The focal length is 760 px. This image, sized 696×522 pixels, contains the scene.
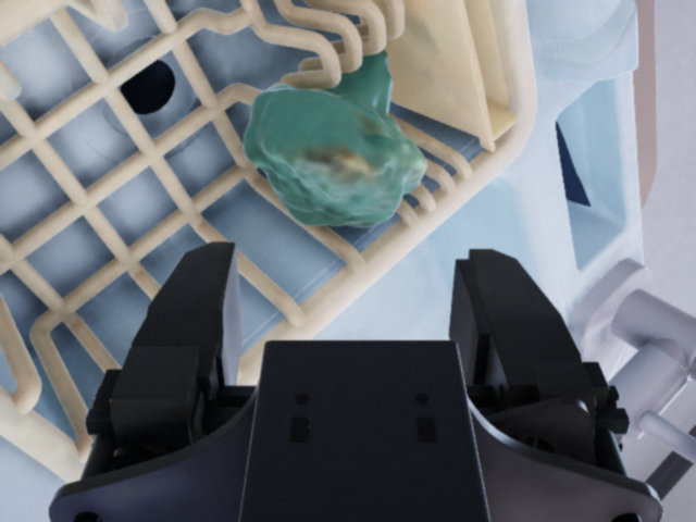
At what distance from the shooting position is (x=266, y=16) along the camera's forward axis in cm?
24.5

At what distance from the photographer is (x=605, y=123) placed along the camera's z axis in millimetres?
313

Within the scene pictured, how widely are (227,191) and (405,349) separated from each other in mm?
173

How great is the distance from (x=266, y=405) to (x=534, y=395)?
0.060 metres

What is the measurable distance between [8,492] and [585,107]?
0.252 metres

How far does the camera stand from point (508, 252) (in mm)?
324

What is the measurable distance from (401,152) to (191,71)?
68mm

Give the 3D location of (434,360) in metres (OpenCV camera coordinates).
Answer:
(0.012, 0.013, 0.103)

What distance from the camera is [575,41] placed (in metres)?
0.250

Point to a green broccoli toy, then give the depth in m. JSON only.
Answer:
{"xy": [353, 134], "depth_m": 0.206}

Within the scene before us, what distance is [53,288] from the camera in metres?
0.241

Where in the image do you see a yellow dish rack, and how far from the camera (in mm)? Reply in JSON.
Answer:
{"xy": [449, 79], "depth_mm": 238}

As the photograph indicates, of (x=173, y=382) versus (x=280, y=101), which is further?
(x=280, y=101)

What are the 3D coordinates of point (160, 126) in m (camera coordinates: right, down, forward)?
(-0.059, -0.042, 0.242)

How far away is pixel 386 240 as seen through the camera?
0.792 feet

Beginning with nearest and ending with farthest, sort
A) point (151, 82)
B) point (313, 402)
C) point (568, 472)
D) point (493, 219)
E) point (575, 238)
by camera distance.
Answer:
point (313, 402) < point (568, 472) < point (151, 82) < point (493, 219) < point (575, 238)

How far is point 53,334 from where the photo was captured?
249 mm

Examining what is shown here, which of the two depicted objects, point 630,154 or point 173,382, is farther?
point 630,154

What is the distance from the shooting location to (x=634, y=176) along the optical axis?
1.100 feet
